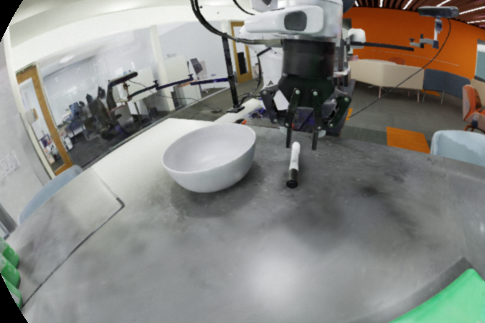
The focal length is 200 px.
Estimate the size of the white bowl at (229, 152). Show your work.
Actual span ≈ 14.4 cm
Opposite edges: (168, 173), (256, 143)
Span in the image = √((256 − 168)² + (173 − 143)²) = 93 px
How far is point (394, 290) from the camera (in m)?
0.149
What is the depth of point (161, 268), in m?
0.205
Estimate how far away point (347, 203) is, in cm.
27.2
